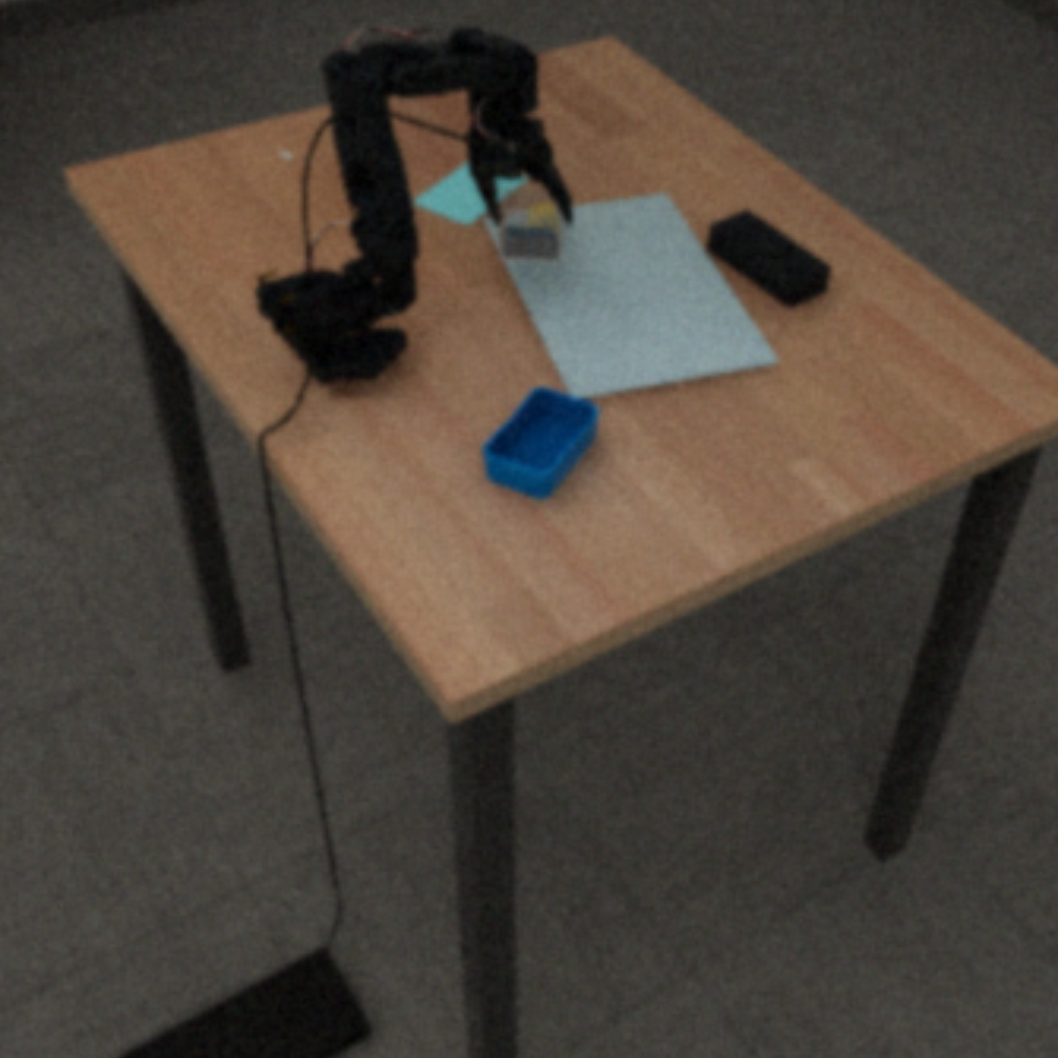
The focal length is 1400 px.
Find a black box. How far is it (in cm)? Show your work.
Location: (769, 260)
Endpoints: (717, 221), (820, 295)
Size in the image = √((820 - 717)² + (295 - 221)²) = 127 px
Real size ≈ 12.8 cm
Depth = focal length × real size / size in the image = 1400 × 12.8 / 127 = 141.1 cm
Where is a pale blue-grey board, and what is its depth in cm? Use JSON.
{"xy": [598, 314], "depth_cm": 129.5}
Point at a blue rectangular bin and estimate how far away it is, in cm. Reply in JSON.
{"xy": [529, 437], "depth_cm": 116.9}
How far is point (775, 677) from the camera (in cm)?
198.5
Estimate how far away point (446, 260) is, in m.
1.348
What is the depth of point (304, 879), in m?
1.706
